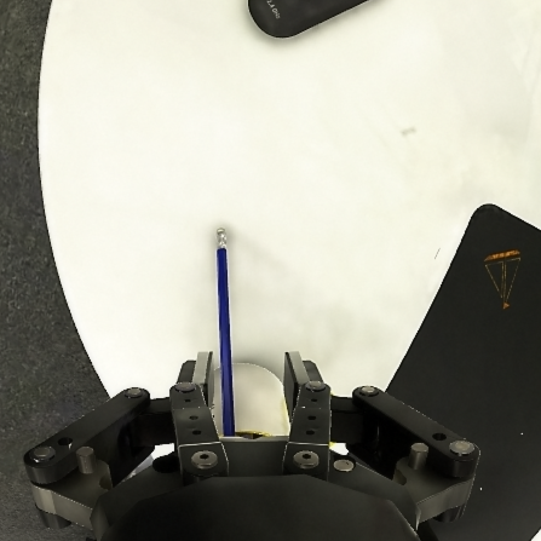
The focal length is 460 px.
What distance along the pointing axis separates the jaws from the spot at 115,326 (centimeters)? about 14.6 centimeters
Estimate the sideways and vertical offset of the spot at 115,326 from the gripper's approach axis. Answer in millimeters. left: 103 millimeters and down: 30 millimeters
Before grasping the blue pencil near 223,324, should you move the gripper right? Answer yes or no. no
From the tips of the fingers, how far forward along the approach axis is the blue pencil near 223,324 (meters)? about 0.092 meters
